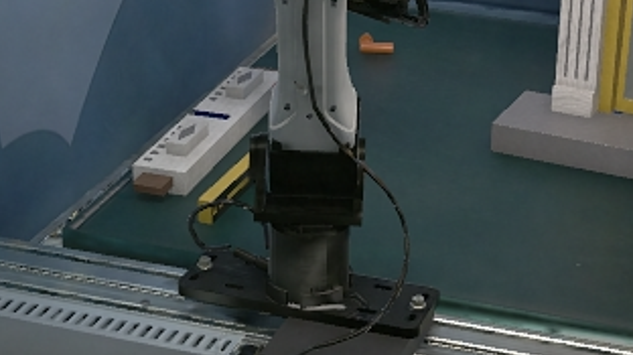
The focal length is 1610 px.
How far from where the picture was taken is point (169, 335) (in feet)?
4.14

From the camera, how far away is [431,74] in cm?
178.6

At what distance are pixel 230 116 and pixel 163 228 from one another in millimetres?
214

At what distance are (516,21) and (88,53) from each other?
608 millimetres

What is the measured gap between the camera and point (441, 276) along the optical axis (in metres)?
1.35

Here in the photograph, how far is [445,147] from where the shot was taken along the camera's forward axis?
1601mm

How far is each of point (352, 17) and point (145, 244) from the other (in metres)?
0.64

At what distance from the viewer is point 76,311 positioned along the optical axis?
1.30m

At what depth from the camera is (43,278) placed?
135.3 centimetres

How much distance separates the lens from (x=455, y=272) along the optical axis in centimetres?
135.8

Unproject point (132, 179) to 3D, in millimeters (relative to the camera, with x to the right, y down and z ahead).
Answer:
(-171, 2, 1525)

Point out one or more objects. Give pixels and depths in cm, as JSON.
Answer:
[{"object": "long white block", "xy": [203, 138], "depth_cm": 155.1}]

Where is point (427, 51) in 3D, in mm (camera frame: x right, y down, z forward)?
(128, -145, 1851)

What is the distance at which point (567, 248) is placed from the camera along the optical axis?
4.595ft

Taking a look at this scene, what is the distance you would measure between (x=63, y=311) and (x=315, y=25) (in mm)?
344
